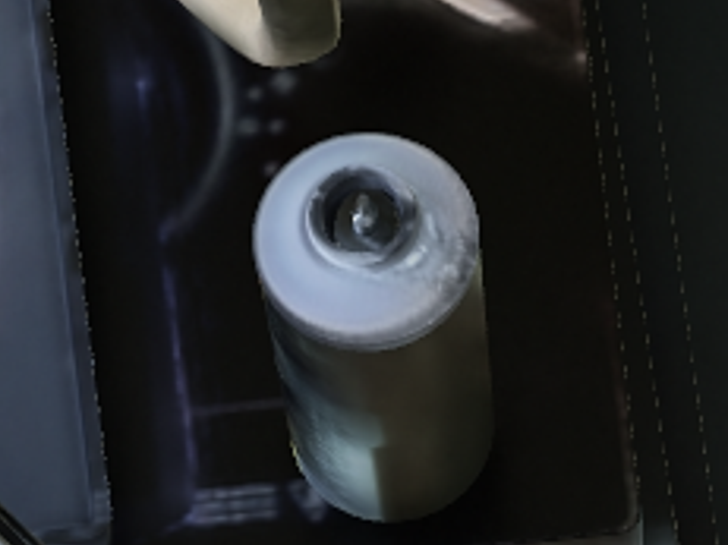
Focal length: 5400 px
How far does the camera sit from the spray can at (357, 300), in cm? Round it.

~167 cm.

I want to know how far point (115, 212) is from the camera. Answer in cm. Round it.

~188 cm.

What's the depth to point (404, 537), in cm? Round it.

~184 cm.

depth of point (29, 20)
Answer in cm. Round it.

~189 cm.

